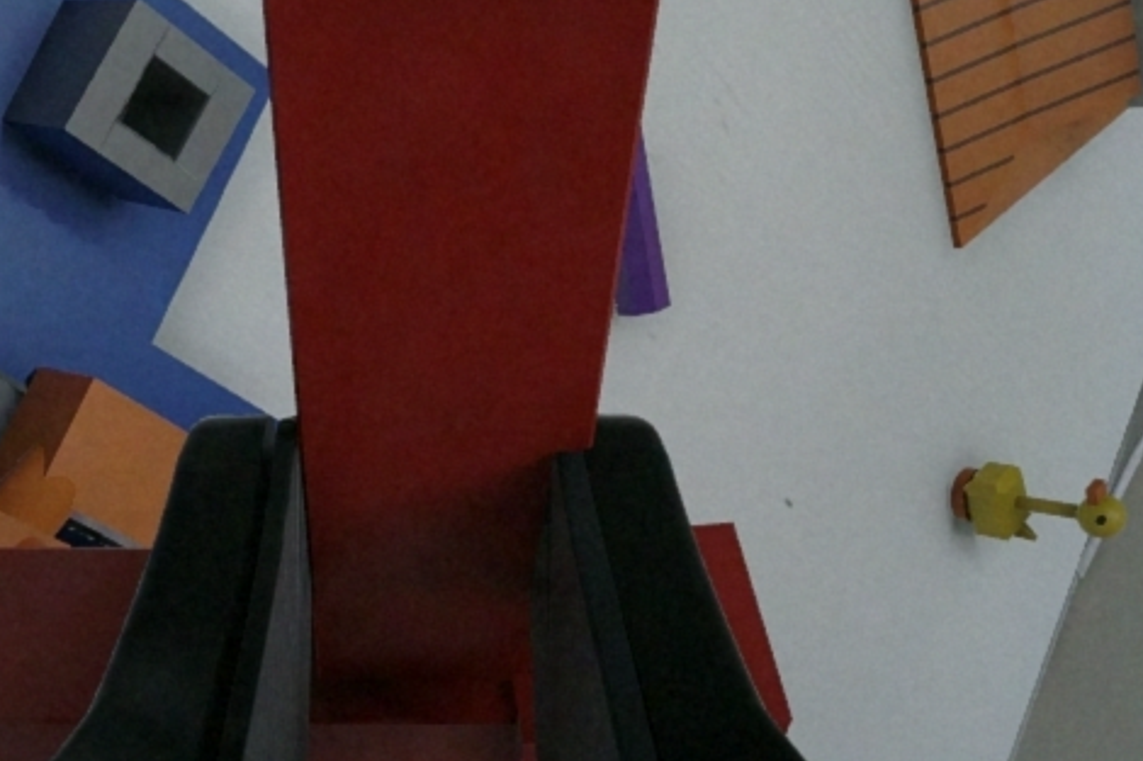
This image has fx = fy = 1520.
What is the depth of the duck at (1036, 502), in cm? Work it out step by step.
Real span ≈ 5.6 cm
Edges: (951, 497), (1125, 508)
Span in pixels = √((1125 - 951)² + (508 - 497)²) = 174 px
Depth = focal length × real span / span in pixels = 1520 × 5.6 / 174 = 48.9 cm
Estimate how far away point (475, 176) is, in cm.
7.7
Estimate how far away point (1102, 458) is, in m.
0.607
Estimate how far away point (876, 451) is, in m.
0.500
